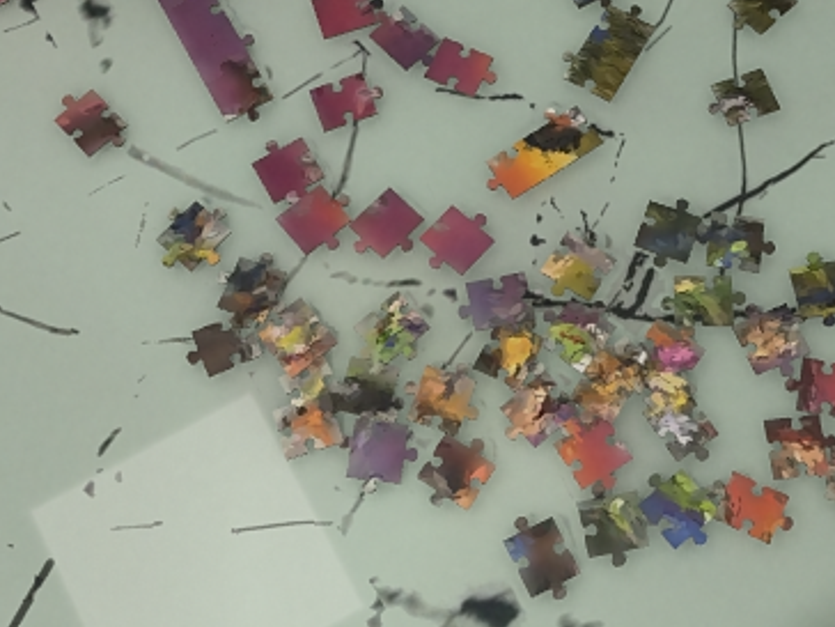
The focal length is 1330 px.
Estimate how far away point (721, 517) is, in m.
0.69
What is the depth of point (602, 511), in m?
0.70
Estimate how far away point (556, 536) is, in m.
0.69
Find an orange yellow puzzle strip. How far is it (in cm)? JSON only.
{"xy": [567, 136], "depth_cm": 75.9}
